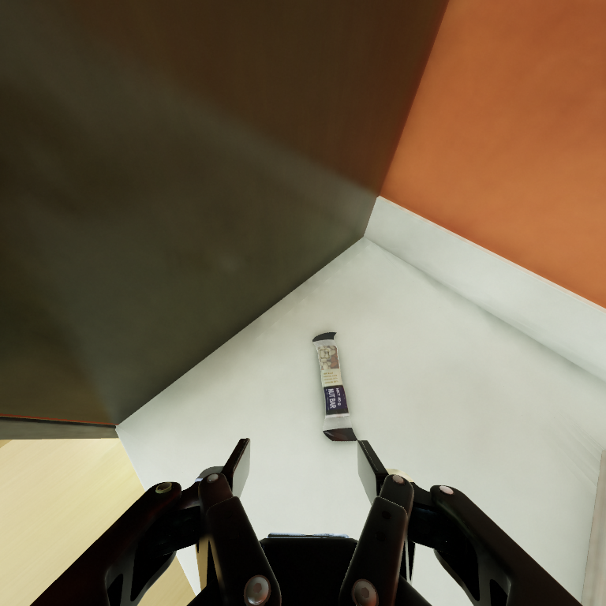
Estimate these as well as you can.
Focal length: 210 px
[request] At what distance from the camera does the point at (x=387, y=50) appear (mm)?
[reply] 238 millimetres
[request] Which one is less deep in the scene, the point at (x=79, y=508) or the point at (x=248, y=368)?
[reply] the point at (x=248, y=368)
[request] If I'm looking through this camera, how far away is the wrapped snack at (x=335, y=419) (mm)?
[reply] 302 millimetres
[request] Which is farther from the spot the photo was taken from, the point at (x=211, y=105) or the point at (x=467, y=503)?
[reply] the point at (x=211, y=105)
[request] How far into the scene is the point at (x=46, y=294), counting from the camera (mm)?
[reply] 152 millimetres
[request] What's the distance to the point at (x=86, y=214) from the camera position (mm)?
[reply] 141 millimetres
